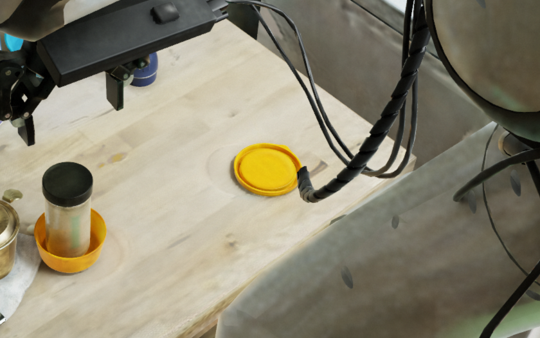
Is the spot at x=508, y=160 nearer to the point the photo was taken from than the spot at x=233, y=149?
yep
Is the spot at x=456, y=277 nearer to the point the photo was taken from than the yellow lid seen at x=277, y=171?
yep
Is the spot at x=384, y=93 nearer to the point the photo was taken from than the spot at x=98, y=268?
nope
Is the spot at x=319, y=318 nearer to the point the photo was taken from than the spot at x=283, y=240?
yep
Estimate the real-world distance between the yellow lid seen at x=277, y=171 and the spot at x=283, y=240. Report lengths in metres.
approximately 0.098 m
